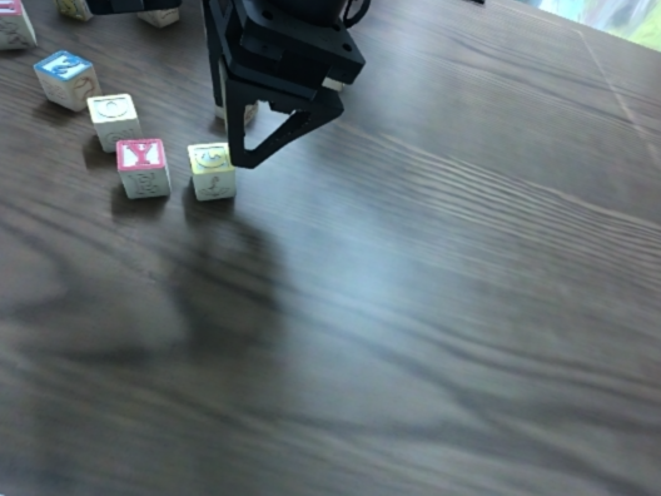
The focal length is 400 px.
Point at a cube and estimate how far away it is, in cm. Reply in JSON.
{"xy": [75, 82], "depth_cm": 32.4}
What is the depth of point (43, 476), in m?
0.204
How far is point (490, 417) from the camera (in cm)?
27.3
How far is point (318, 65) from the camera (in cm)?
20.5
